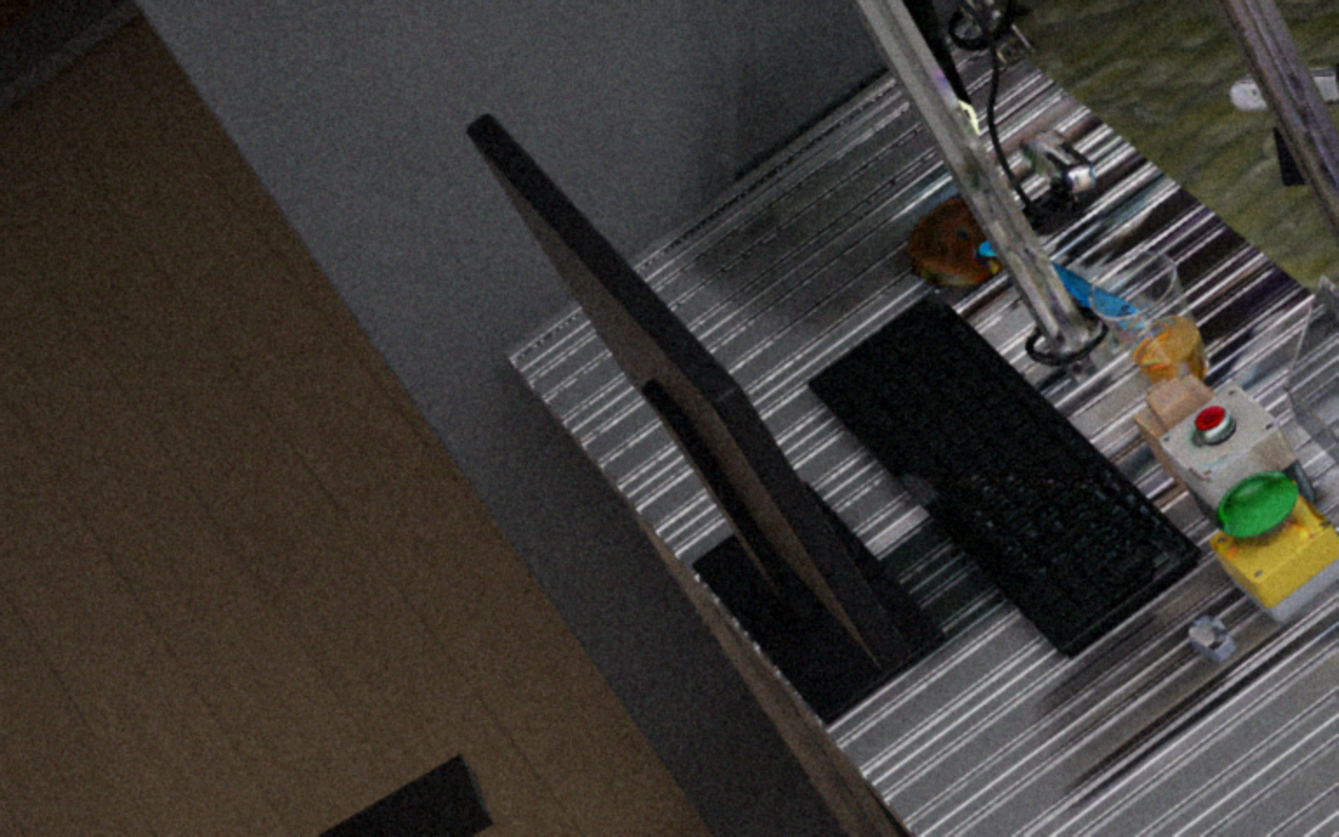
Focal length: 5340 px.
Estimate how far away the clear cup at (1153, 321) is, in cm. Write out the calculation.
Physical size ~ 6.3 cm
Edge pixels: (1114, 336), (1190, 308)
Size in pixels = sqrt((1190 - 1114)**2 + (336 - 308)**2) = 81 px
Distance = focal length * physical size / size in pixels = 5340 * 6.3 / 81 = 415.3 cm
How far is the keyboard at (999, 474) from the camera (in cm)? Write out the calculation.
Physical size ~ 13.4 cm
Edge pixels: (942, 529), (1063, 415)
Size in pixels = sqrt((1063 - 942)**2 + (529 - 415)**2) = 166 px
Distance = focal length * physical size / size in pixels = 5340 * 13.4 / 166 = 431.1 cm
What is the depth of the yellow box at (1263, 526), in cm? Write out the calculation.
Physical size ~ 10.1 cm
Edge pixels: (1232, 486), (1316, 595)
Size in pixels = sqrt((1316 - 1232)**2 + (595 - 486)**2) = 138 px
Distance = focal length * physical size / size in pixels = 5340 * 10.1 / 138 = 390.8 cm
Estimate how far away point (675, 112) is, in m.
4.627
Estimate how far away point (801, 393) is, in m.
4.398
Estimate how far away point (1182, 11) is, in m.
4.524
